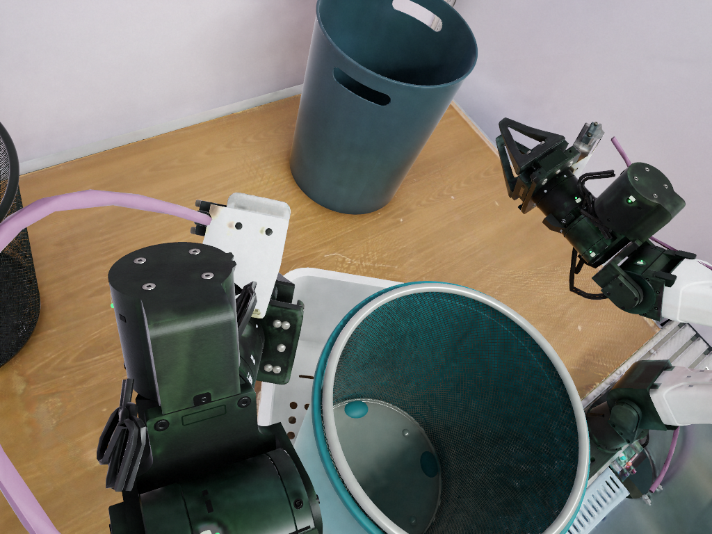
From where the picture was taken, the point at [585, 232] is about 668mm away.
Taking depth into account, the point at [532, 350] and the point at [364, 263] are 384mm apart.
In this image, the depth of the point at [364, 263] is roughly 886mm.
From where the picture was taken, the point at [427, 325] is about 590mm away.
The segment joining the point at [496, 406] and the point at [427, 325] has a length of 119mm.
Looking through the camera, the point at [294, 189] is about 924mm away.
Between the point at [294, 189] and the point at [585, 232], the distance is 458mm.
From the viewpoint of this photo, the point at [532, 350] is 546mm away.
